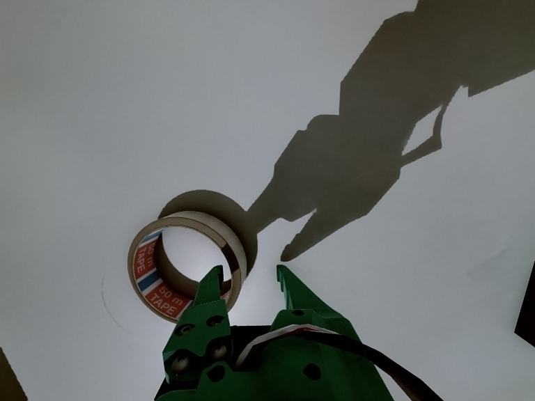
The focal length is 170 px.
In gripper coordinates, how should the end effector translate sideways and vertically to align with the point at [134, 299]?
To line the gripper up with the point at [134, 299] in its own frame, it should move 122 mm to the left and 45 mm down.

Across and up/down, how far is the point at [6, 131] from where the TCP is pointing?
Along its own axes, the gripper should go toward the point at [6, 131] by 219 mm to the left and 110 mm up.

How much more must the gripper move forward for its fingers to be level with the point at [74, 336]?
Along the gripper's pointing direction, the point at [74, 336] lies ahead of the fingertips by 29 mm.

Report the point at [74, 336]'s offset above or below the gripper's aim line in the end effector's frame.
The end-effector-frame vertical offset from the gripper line to the point at [74, 336] comes out to 95 mm down.

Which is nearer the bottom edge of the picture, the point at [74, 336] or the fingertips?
The point at [74, 336] is closer to the bottom edge than the fingertips.

